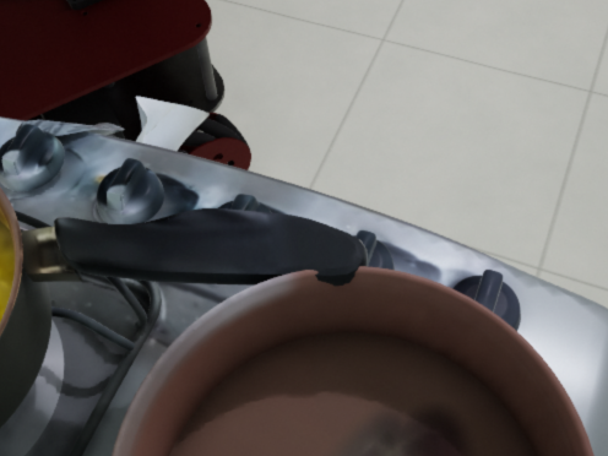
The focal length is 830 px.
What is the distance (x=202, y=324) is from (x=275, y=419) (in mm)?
68

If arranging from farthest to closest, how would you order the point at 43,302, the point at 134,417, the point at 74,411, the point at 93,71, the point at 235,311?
the point at 93,71 > the point at 74,411 > the point at 43,302 > the point at 235,311 > the point at 134,417

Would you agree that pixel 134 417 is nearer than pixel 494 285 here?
Yes

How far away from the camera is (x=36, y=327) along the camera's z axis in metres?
0.44

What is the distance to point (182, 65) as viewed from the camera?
1616 mm

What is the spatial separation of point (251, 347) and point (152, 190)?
166 millimetres

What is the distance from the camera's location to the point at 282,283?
0.39 m

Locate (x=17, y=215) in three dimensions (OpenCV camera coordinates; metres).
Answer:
(-0.177, -0.008, 0.513)

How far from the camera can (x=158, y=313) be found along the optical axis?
20.04 inches

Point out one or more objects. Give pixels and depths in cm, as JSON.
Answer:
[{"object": "stove knob", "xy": [136, 188], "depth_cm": 54.4}, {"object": "stove grate", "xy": [119, 374], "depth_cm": 48.7}]

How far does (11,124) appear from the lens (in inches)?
24.07

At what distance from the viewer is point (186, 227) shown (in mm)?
414

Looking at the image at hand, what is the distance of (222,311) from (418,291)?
0.298ft

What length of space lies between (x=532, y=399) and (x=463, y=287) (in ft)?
0.41

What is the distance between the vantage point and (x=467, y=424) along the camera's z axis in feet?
1.33

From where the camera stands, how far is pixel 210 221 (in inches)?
16.30

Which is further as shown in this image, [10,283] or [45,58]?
[45,58]

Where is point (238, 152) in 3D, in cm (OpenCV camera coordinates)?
(-12.1, -13.9, 153.4)
